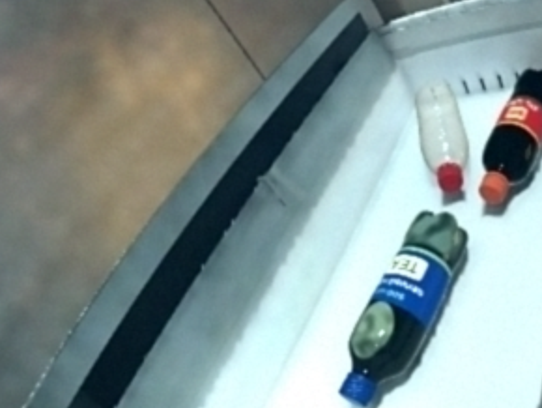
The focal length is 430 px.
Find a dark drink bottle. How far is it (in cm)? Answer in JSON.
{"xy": [511, 148], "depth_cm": 42.3}
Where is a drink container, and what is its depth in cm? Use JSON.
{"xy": [417, 266], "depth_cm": 38.8}
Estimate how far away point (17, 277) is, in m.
0.232
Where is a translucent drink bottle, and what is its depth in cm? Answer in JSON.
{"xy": [443, 103], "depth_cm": 54.9}
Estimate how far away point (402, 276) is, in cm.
38.7
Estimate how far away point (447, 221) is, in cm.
40.8
